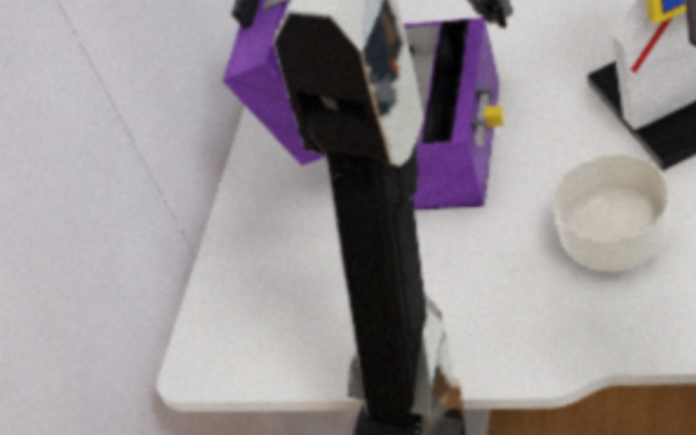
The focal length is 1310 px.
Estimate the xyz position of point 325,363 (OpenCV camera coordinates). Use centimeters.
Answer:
(-2.1, 13.8, 124.8)

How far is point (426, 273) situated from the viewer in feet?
4.24

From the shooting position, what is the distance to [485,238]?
1303 millimetres

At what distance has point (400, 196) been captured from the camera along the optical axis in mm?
1009

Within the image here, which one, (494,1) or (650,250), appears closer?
(494,1)

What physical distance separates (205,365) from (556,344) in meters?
0.34

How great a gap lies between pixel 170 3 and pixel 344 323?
1.237 feet

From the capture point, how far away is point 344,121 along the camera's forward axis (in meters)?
0.96

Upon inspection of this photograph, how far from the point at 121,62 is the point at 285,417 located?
0.55m

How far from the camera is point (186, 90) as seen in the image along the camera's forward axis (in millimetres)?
1409

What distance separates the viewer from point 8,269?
1.10 m

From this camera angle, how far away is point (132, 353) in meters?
1.29

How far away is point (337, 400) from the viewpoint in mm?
1214

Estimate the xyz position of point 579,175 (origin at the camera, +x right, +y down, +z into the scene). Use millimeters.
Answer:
(224, -42, 1263)

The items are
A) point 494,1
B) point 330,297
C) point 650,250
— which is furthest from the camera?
point 330,297

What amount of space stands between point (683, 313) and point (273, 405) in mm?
391
